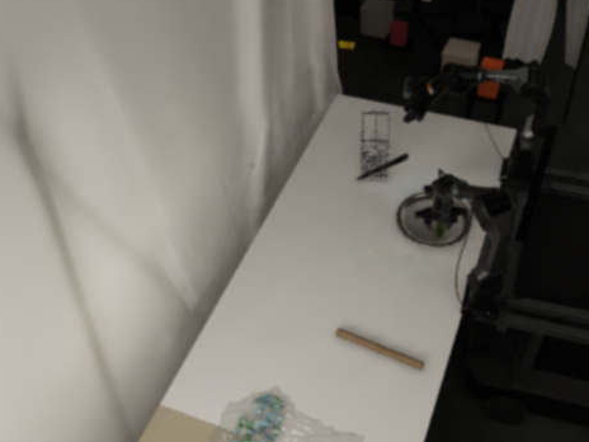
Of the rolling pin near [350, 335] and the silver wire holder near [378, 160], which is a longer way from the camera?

The silver wire holder.

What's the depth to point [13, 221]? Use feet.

4.5 feet.

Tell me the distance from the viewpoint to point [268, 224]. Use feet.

7.7 feet.

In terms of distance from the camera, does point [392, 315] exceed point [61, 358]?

Yes.

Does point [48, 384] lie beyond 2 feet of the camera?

Yes.

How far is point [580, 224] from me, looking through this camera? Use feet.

7.4 feet.

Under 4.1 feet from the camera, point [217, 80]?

No.

